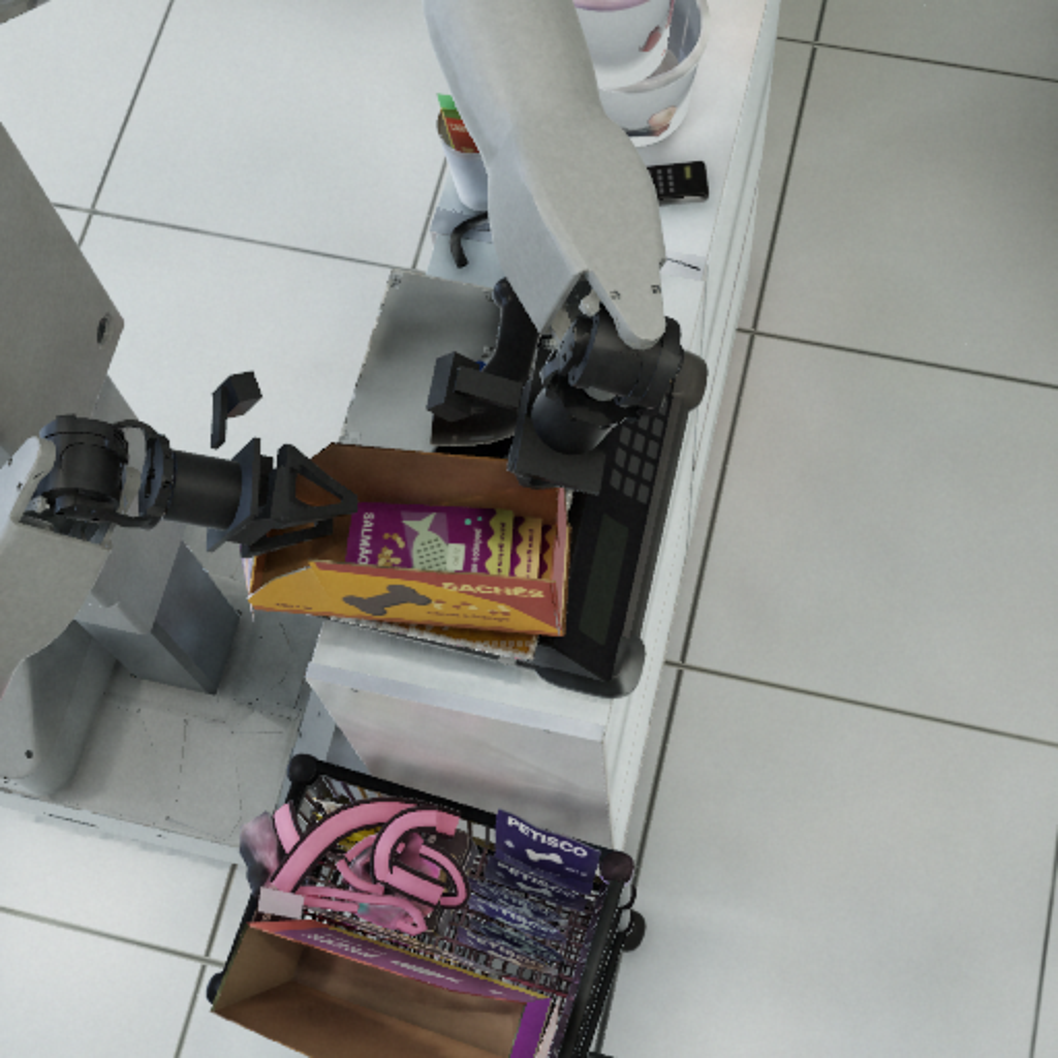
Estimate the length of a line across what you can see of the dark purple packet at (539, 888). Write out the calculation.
Real size ≈ 11.7 cm
Edge pixels: (486, 866), (584, 907)
Apparent size = √((584 − 486)² + (907 − 866)²) = 106 px
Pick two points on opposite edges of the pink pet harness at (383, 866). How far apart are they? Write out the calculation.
Real size ≈ 23.9 cm
Edge pixels: (246, 866), (460, 866)
Apparent size = 460 − 246 = 214 px
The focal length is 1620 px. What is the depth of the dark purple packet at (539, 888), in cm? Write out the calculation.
Depth = focal length × real size ÷ apparent size = 1620 × 11.7 ÷ 106 = 178.8 cm
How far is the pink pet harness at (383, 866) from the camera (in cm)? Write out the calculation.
Depth = focal length × real size ÷ apparent size = 1620 × 23.9 ÷ 214 = 180.9 cm
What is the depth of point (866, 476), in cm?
250.8
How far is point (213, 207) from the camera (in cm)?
275.6
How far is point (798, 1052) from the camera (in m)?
2.21
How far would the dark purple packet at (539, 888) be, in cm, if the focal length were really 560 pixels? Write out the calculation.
Depth = focal length × real size ÷ apparent size = 560 × 11.7 ÷ 106 = 61.8 cm
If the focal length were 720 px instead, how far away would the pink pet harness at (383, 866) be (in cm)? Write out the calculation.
Depth = focal length × real size ÷ apparent size = 720 × 23.9 ÷ 214 = 80.4 cm
